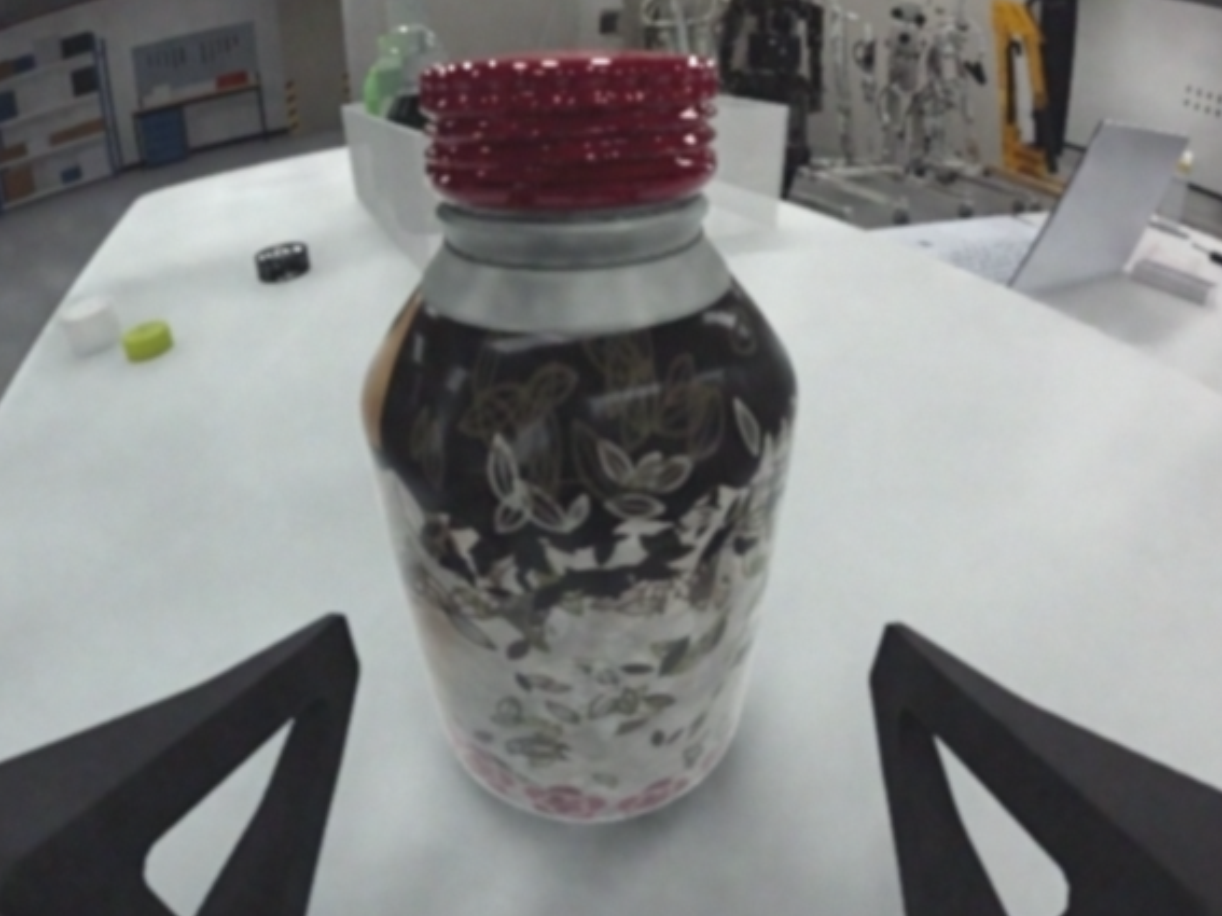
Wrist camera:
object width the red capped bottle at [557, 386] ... 0.055 meters
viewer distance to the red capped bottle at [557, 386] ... 0.076 meters
